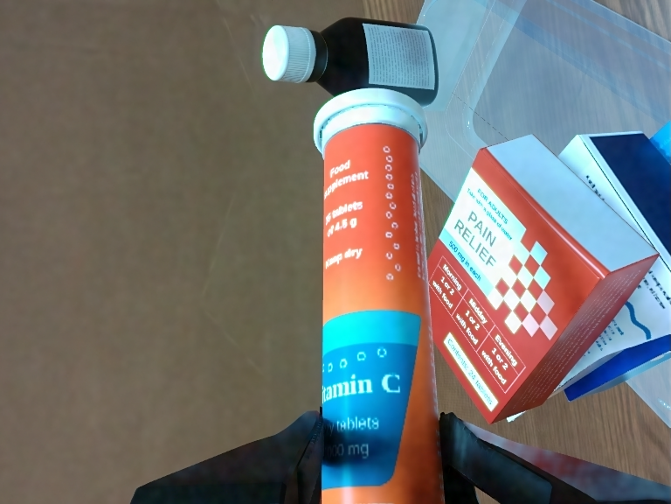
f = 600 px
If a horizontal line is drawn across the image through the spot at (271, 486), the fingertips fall above it.
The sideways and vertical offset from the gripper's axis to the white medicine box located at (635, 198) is 9.5 centimeters to the right and 4.8 centimeters up.
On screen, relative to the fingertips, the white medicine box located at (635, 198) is higher.
